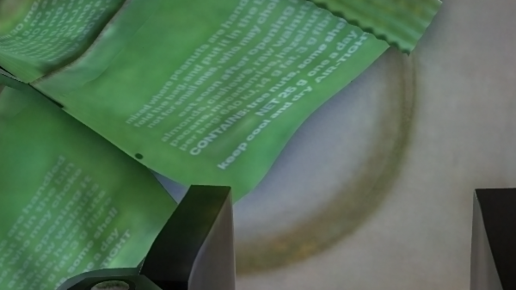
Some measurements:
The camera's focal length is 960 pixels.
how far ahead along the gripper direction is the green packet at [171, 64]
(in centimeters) 4.5 cm
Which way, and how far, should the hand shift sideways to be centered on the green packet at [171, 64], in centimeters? left 3.7 cm
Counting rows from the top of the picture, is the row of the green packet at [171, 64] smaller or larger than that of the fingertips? smaller
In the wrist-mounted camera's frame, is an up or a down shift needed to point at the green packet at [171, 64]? up
